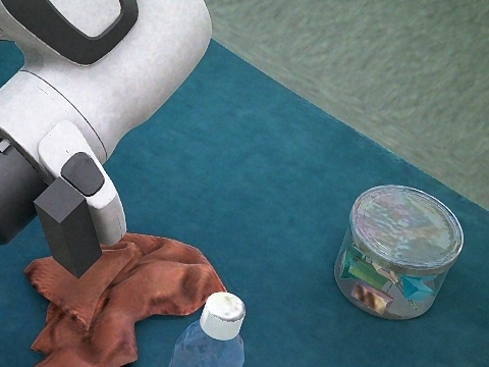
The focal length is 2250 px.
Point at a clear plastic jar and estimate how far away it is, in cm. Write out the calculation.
Pixel: (388, 295)
Opposite edges: (335, 261), (433, 301)
Size in the image = sqrt((433 - 335)^2 + (301 - 261)^2) = 106 px
Real size ≈ 9.3 cm
Distance = focal length * real size / size in the image = 2250 * 9.3 / 106 = 197.4 cm
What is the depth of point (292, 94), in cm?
217.1
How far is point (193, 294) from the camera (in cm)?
193.3
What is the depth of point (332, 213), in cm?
205.9
